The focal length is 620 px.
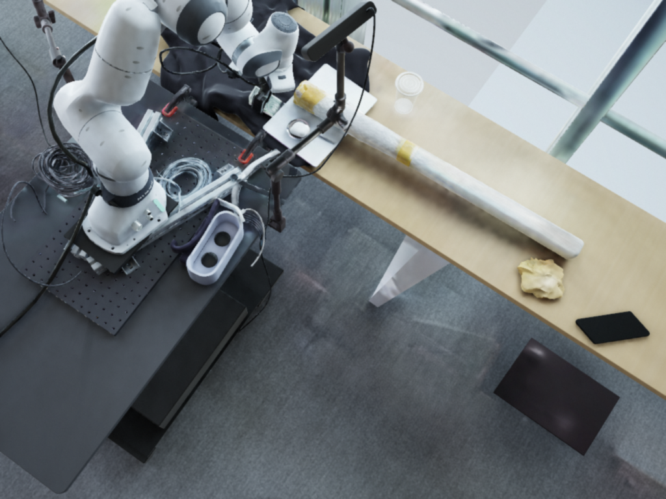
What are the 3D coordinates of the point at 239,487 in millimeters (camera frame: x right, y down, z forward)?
(-321, 815, 2132)

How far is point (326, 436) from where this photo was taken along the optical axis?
220.5 centimetres

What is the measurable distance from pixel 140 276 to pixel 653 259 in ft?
4.581

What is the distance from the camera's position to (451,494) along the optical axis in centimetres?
215.6

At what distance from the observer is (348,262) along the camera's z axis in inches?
96.12

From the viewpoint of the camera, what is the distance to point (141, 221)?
156.1cm

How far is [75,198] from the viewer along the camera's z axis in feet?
5.498

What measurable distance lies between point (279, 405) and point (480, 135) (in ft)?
3.813

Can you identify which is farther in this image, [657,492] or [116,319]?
[657,492]

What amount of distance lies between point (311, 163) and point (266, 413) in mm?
959

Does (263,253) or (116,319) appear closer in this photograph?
(116,319)

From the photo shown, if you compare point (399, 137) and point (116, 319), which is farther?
point (399, 137)

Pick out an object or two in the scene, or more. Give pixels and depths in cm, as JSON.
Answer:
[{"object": "long white roll", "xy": [440, 171], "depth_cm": 172.3}, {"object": "black phone", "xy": [607, 332], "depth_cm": 165.5}]

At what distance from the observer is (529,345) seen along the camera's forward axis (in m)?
2.352

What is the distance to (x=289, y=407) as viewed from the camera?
2235 mm

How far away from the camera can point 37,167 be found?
2523 millimetres

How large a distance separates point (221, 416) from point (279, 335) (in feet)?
1.162

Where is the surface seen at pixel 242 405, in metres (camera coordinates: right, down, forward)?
(-0.322, 0.557, 2.230)
